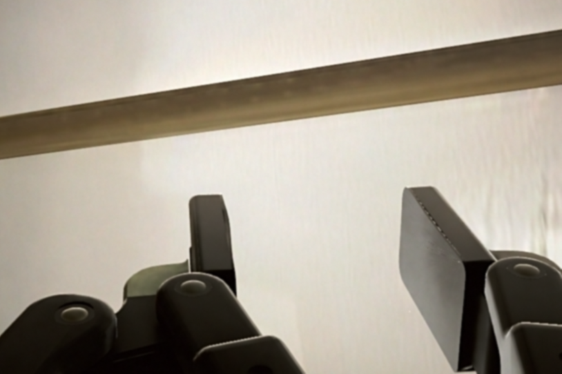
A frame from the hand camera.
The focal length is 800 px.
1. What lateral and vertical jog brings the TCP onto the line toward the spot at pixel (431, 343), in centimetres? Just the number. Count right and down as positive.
+7.2, +10.7
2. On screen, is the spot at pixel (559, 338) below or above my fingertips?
below
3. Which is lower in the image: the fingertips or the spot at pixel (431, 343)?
the spot at pixel (431, 343)
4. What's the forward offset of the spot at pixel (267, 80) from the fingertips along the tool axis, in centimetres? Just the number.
18.2
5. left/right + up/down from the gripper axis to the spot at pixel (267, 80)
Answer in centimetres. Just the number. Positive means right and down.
+1.2, +1.5
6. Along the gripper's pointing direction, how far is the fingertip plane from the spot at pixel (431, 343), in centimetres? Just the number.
11.5
